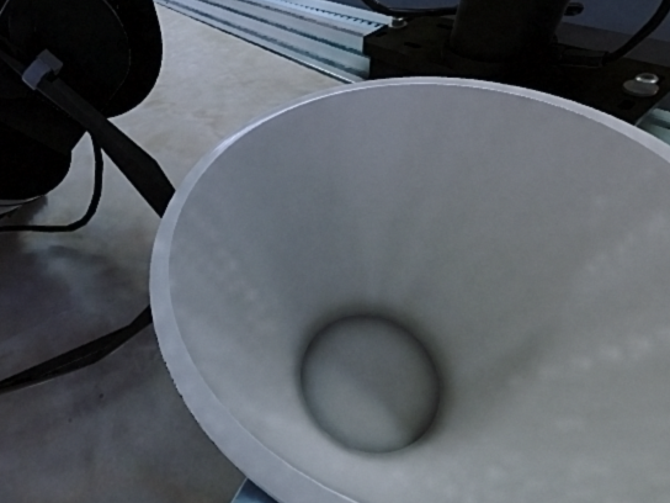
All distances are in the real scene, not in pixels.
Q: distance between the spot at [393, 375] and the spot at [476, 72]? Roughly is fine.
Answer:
0.21 m.
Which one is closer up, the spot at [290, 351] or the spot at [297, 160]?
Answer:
The spot at [297, 160].
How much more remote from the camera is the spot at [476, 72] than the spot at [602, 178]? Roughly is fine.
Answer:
0.17 m.
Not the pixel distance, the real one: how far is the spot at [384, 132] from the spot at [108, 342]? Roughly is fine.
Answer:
0.13 m.
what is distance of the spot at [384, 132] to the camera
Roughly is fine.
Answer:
0.09 m.
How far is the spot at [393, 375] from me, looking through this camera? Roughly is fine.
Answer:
0.13 m.
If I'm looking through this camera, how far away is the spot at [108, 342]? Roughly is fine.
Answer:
0.11 m.
